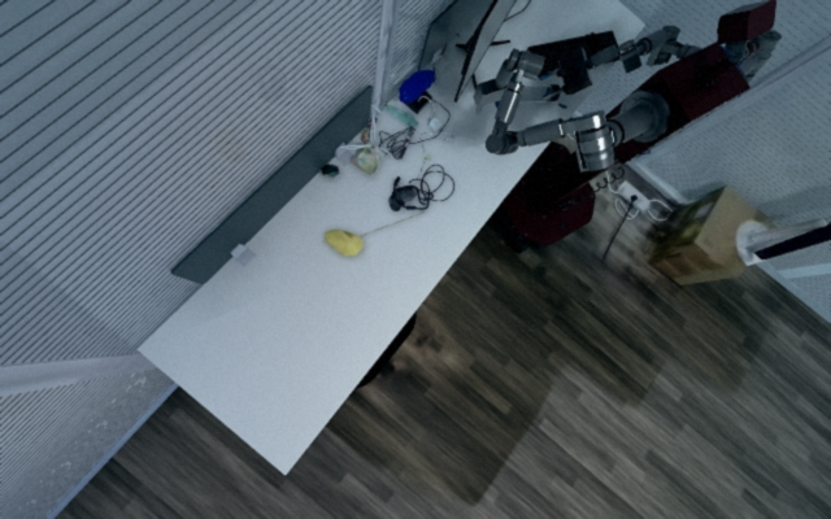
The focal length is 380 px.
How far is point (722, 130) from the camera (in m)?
2.009
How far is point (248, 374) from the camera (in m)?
1.235
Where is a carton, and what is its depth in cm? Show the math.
Pixel: (712, 248)
Opposite edges: (672, 210), (746, 268)
Span in pixels = sqrt((746 - 672)^2 + (268 - 210)^2) = 94 px
True span ≈ 55.0 cm
Depth = focal length * true span / span in pixels = 380 * 55.0 / 94 = 222.3 cm
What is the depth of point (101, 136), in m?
0.584
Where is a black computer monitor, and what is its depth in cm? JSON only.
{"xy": [475, 42], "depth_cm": 115.0}
